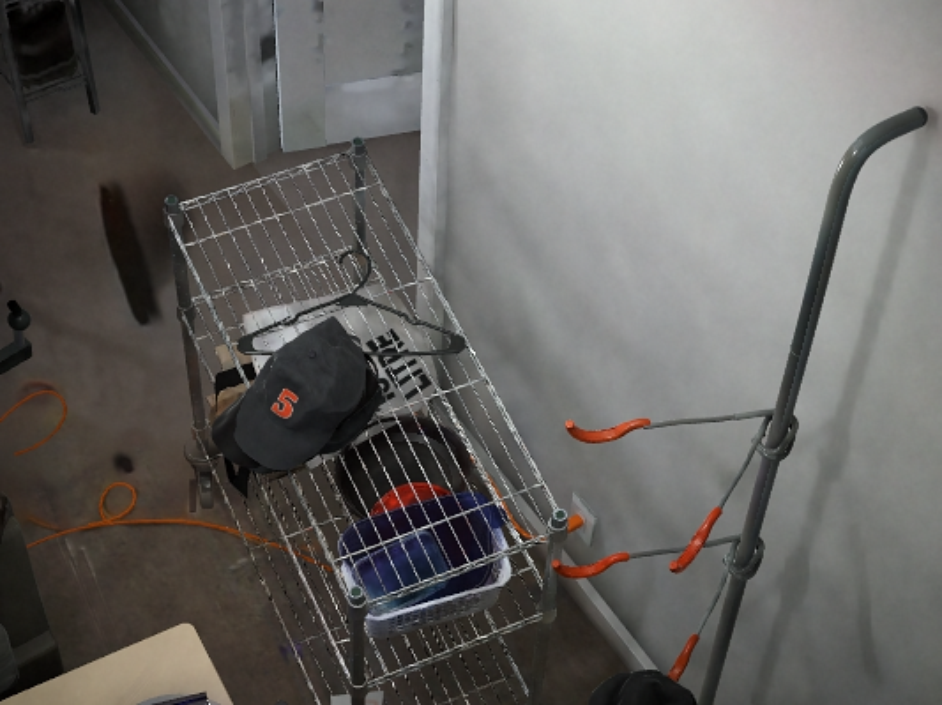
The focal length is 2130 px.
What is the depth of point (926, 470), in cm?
319.9
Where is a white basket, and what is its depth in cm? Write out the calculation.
Pixel: (373, 626)
Edge pixels: (371, 634), (510, 577)
Size in the image = √((510 − 371)² + (634 − 577)²) = 150 px
Real size ≈ 27.1 cm
Depth = focal length × real size / size in the image = 2130 × 27.1 / 150 = 384.8 cm
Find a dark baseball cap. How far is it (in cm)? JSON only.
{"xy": [235, 453], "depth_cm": 364.0}
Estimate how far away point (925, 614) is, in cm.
340.7
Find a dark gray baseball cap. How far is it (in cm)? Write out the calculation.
Pixel: (326, 370)
Edge pixels: (251, 457), (351, 334)
Size in the image = √((351 − 251)² + (457 − 334)²) = 159 px
Real size ≈ 27.3 cm
Depth = focal length × real size / size in the image = 2130 × 27.3 / 159 = 365.7 cm
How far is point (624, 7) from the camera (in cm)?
332.9
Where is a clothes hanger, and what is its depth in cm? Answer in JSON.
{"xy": [246, 348], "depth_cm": 378.9}
